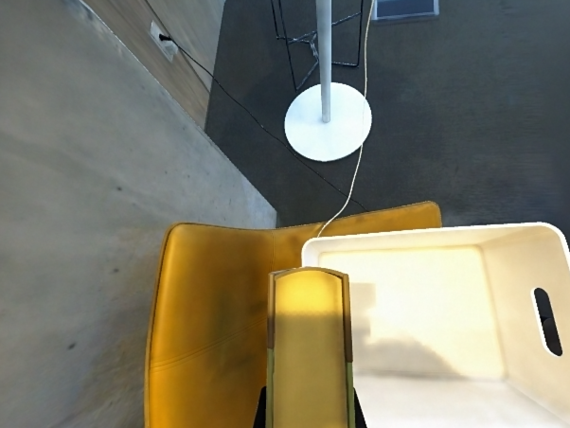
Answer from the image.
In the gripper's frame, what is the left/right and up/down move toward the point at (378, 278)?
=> Right: 17.4 cm, down: 4.3 cm
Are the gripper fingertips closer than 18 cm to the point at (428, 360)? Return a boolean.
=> False
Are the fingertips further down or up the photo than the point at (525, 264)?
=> Down
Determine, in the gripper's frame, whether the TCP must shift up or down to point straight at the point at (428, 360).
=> Down
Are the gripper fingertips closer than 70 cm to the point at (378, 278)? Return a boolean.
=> True
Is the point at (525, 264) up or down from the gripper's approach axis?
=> Up
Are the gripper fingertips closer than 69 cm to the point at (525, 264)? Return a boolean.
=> True
